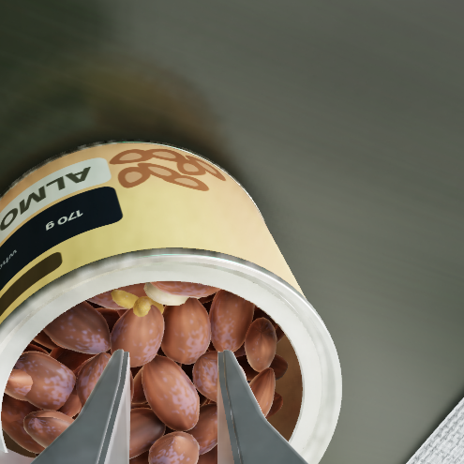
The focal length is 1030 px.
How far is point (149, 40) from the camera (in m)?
0.247
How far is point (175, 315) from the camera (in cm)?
23.8
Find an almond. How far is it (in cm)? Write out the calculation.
Location: (142, 329)
Endpoints: (116, 323), (160, 345)
Size in pixels = sqrt((160 - 116)^2 + (345 - 323)^2) = 49 px
Real size: about 1.2 cm
Depth = focal length * real size / size in pixels = 1030 * 1.2 / 49 = 25.2 cm
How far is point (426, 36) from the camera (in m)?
0.260
